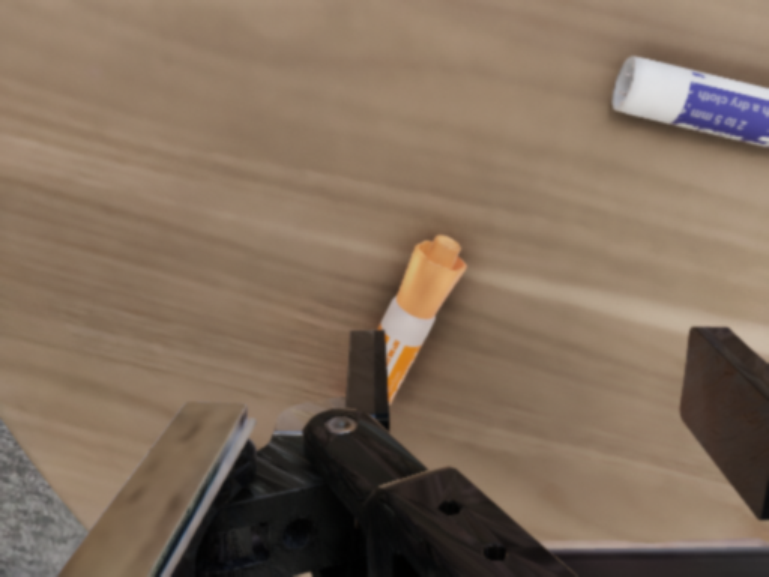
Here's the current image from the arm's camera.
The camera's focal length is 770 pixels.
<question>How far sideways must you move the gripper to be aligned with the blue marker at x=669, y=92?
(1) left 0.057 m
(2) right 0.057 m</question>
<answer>2</answer>
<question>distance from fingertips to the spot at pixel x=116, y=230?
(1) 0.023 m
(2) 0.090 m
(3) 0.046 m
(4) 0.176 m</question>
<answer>4</answer>
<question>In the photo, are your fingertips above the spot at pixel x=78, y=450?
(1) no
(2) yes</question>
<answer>2</answer>
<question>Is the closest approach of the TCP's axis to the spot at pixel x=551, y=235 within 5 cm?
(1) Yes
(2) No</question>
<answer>1</answer>
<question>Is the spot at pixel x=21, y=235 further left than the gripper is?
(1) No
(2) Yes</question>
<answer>2</answer>
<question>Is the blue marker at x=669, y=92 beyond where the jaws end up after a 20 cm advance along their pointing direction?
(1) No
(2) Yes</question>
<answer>1</answer>
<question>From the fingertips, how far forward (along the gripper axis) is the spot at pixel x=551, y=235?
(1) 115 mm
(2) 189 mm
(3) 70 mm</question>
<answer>1</answer>
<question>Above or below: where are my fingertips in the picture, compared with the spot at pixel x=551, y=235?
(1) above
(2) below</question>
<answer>2</answer>
